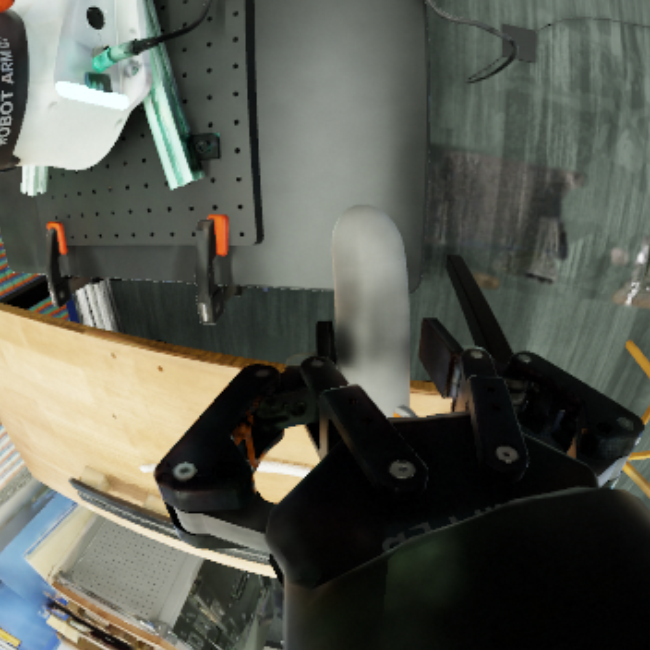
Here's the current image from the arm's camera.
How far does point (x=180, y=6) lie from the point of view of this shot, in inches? Somewhere near 8.7 inches.
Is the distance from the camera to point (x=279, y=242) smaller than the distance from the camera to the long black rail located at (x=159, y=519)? Yes
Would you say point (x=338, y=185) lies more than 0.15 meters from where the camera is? Yes
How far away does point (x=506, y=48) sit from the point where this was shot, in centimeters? Depth: 70.1 centimeters.
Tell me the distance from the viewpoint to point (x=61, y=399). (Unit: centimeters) About 53.4 centimeters from the camera.
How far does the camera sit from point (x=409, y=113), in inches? Its depth is about 10.1 inches.
